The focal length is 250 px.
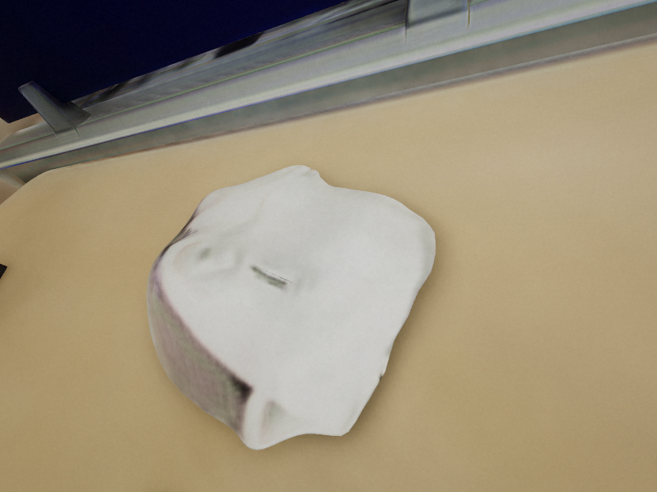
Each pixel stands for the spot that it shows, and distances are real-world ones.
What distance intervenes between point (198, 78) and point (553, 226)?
451 millimetres

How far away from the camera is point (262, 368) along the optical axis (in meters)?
0.118

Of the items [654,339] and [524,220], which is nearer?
[654,339]

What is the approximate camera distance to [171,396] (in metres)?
0.157

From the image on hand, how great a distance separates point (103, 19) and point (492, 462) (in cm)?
52.8

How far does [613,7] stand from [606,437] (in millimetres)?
315

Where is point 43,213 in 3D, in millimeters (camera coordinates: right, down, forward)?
(-459, -53, 385)

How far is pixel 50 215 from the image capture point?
1.215 ft

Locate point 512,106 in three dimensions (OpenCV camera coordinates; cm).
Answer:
(16.3, -12.5, 21.8)

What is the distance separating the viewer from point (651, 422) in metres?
0.099

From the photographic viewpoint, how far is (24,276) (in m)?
0.290

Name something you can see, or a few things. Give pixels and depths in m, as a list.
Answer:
- crumpled white cloth (300,357): 0.120 m

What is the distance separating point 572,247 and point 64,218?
0.565 metres

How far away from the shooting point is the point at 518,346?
0.404 feet

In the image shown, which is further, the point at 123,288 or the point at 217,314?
the point at 123,288

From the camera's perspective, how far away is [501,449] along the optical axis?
0.106m

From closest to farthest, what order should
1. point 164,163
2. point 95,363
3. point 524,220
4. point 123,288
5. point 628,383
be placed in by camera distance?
point 628,383, point 524,220, point 95,363, point 123,288, point 164,163

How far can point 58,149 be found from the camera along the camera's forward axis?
1.444ft
